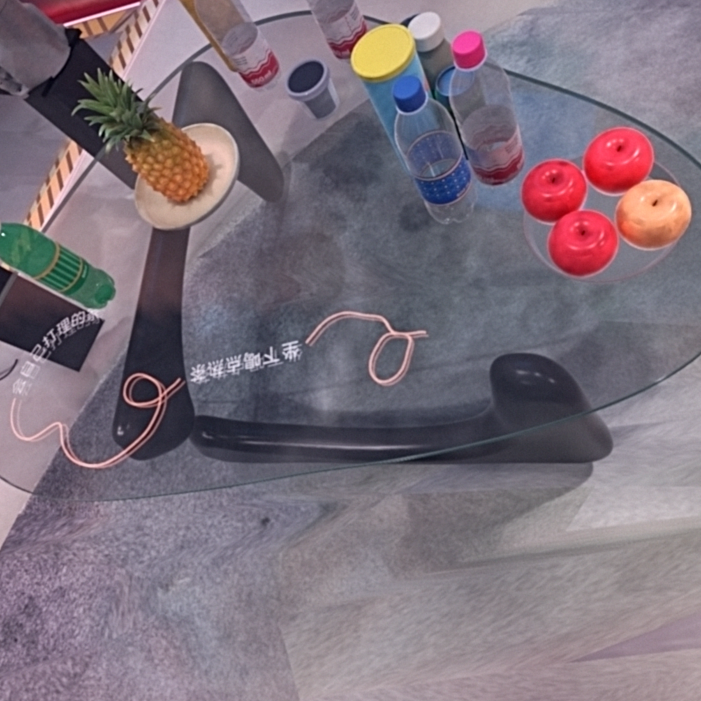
The depth at the orange pineapple at pixel (173, 173) is 35.5 inches.
The empty bottle at pixel (443, 178) appears at a camera distance of 26.7 inches.
The empty bottle at pixel (443, 178) lies at a distance from the green soda bottle at pixel (2, 237) of about 22.5 inches.
